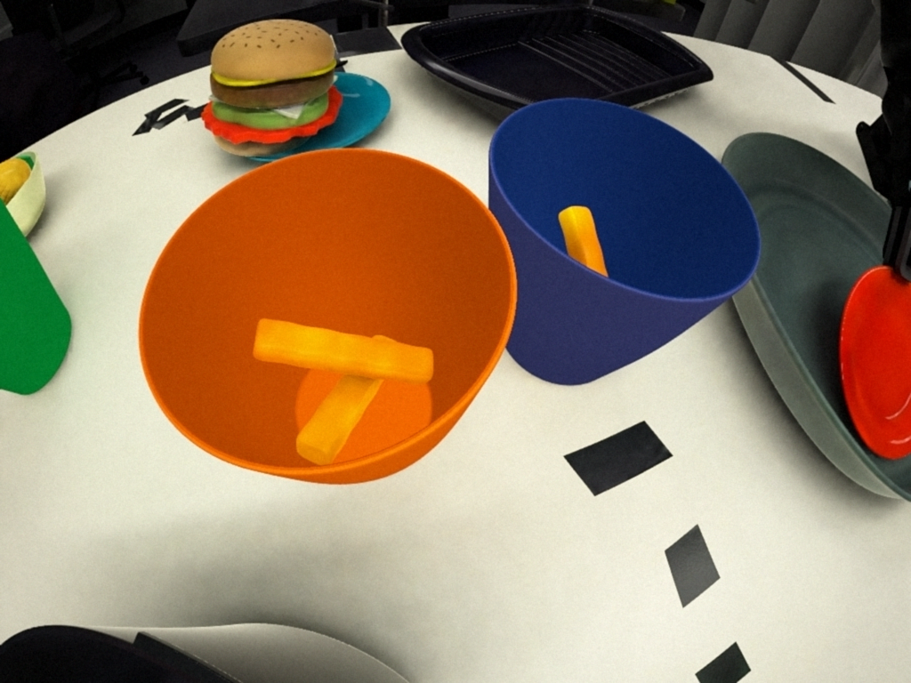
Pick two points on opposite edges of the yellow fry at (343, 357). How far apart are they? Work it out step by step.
Real size ~ 1.2 cm
Opposite edges: (341, 373), (347, 333)
Apparent size = sqrt((347 - 341)**2 + (373 - 333)**2) = 40 px
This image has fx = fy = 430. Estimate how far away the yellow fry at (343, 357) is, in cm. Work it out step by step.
Depth = focal length * real size / apparent size = 430 * 1.2 / 40 = 12.9 cm
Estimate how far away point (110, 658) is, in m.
0.063
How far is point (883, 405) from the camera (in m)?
0.147
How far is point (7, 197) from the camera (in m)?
0.148
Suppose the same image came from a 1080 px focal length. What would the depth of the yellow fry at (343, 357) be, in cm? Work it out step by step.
Depth = focal length * real size / apparent size = 1080 * 1.2 / 40 = 32.4 cm
